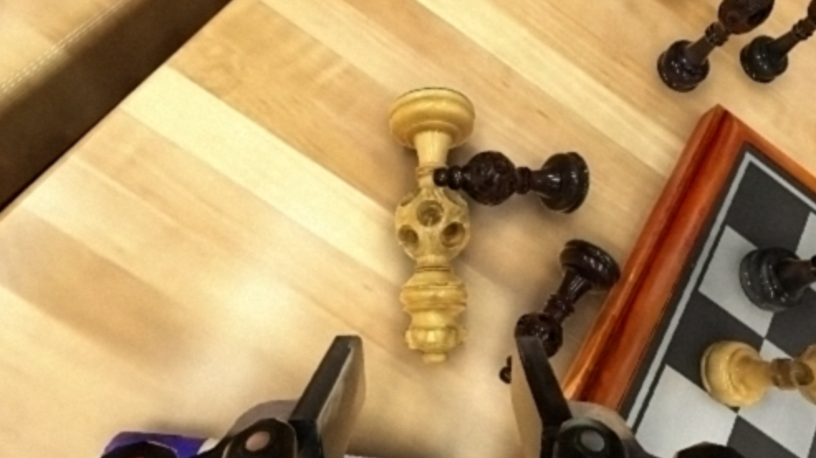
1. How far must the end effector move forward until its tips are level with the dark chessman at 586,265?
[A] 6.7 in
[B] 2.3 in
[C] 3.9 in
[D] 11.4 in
[B] 2.3 in
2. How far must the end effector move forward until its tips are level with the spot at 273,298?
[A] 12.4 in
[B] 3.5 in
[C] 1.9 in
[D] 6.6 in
[C] 1.9 in
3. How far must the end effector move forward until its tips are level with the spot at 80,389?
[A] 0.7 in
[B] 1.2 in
[A] 0.7 in
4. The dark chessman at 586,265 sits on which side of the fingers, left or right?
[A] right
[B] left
[A] right
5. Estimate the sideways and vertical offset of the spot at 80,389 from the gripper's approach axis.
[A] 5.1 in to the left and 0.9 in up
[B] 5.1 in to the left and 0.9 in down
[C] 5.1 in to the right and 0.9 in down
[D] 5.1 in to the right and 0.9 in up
[B] 5.1 in to the left and 0.9 in down
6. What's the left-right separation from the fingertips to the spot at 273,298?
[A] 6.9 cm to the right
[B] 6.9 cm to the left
[B] 6.9 cm to the left
